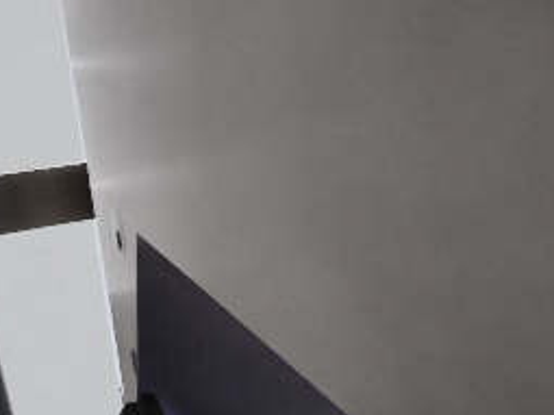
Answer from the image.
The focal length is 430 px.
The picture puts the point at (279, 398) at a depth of 12.1 cm.
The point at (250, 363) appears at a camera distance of 11.7 cm.
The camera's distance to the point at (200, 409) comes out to 12.5 cm.
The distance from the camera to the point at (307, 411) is 12.3 cm.
